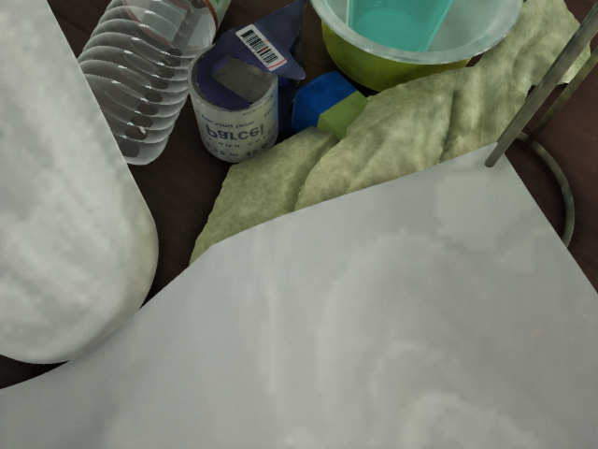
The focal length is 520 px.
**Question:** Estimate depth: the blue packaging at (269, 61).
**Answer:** 289 mm

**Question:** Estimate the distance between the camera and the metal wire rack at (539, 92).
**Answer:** 206 mm

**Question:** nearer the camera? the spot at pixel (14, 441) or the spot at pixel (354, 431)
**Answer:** The spot at pixel (354, 431)

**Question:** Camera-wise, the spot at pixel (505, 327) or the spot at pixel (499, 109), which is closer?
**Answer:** The spot at pixel (505, 327)

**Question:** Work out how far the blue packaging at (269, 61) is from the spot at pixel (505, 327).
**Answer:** 183 mm

